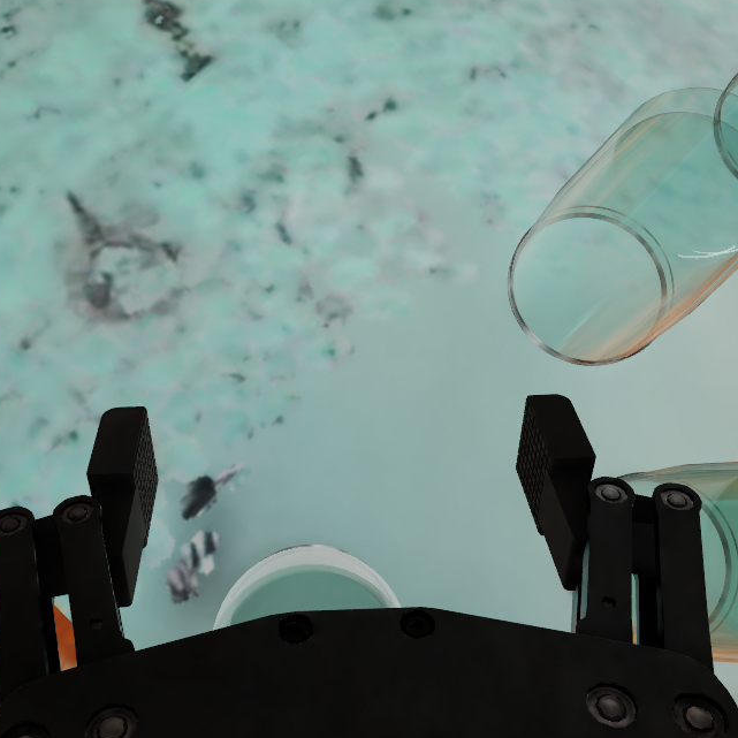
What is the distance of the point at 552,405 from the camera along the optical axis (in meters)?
0.16

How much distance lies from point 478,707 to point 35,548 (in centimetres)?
7.2

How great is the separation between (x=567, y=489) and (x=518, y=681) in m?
0.04

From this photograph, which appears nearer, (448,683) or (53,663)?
(448,683)

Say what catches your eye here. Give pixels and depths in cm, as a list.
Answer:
- glass (648, 185): 24.6 cm

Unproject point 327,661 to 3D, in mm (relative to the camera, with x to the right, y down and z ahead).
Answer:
(-5, 37, 111)

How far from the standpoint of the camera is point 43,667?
0.11 meters

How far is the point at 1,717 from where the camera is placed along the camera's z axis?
103mm

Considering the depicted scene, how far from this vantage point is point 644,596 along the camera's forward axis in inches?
5.72

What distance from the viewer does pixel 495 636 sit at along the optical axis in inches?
4.53

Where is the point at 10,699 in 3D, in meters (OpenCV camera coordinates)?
(-0.044, 0.041, 0.105)

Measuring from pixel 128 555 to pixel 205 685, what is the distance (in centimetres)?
3.7

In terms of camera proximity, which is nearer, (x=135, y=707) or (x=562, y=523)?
(x=135, y=707)

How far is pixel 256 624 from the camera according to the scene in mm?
115

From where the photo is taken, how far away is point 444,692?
10.8cm

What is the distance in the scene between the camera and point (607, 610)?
0.12 metres

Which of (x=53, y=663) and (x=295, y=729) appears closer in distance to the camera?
(x=295, y=729)

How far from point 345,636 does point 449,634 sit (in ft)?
0.04
